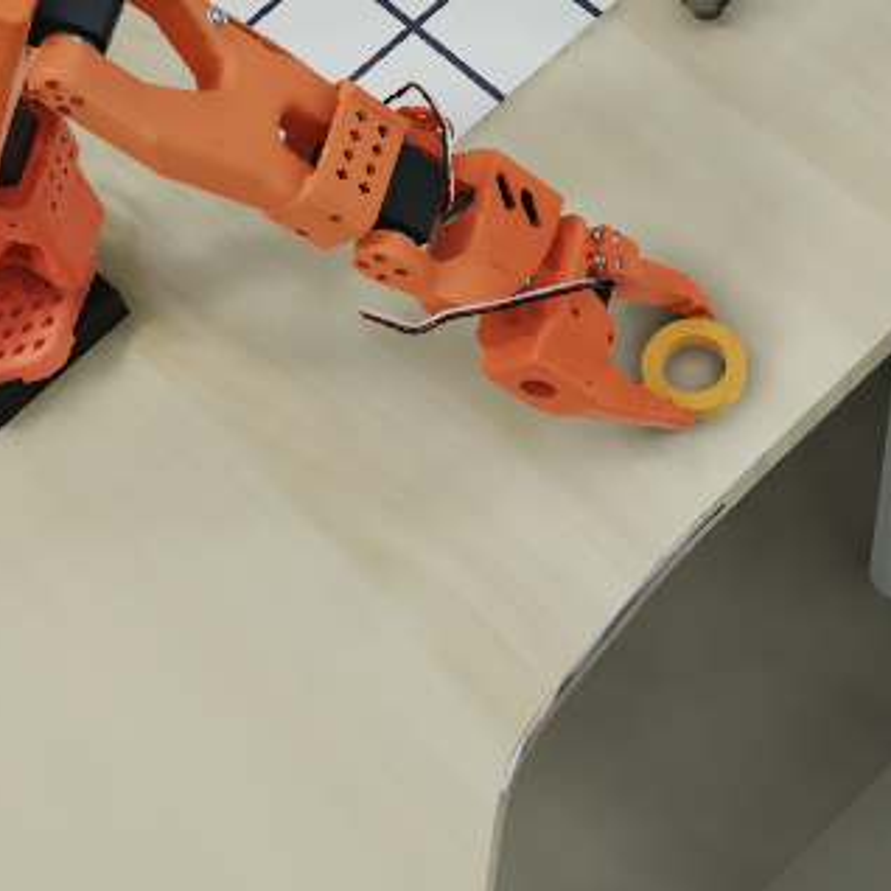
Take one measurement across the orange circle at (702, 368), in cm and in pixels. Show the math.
Actual size ≈ 4.3 cm
Edge pixels: (655, 336), (739, 393)
Apparent size = √((739 − 655)² + (393 − 336)²) = 102 px
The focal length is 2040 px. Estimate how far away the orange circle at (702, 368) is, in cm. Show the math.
Distance = focal length × actual size ÷ apparent size = 2040 × 4.3 ÷ 102 = 86.0 cm
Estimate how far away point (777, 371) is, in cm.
83.9
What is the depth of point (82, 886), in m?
0.800
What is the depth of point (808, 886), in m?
1.485
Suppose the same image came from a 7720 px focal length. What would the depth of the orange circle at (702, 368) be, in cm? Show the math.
Distance = focal length × actual size ÷ apparent size = 7720 × 4.3 ÷ 102 = 325.5 cm
